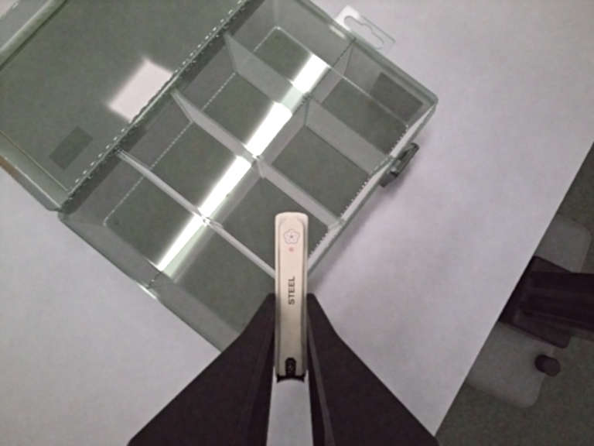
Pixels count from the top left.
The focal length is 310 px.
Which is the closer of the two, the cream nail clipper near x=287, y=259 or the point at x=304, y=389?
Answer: Should be the cream nail clipper near x=287, y=259.
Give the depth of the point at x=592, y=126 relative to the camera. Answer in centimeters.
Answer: Somewhere near 23.2 centimeters.
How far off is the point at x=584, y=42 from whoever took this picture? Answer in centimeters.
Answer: Around 24.0 centimeters.
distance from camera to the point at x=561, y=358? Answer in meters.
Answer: 0.905 meters, roughly.
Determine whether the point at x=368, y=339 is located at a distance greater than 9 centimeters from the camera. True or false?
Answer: True
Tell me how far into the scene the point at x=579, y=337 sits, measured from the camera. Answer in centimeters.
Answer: 58.4 centimeters.
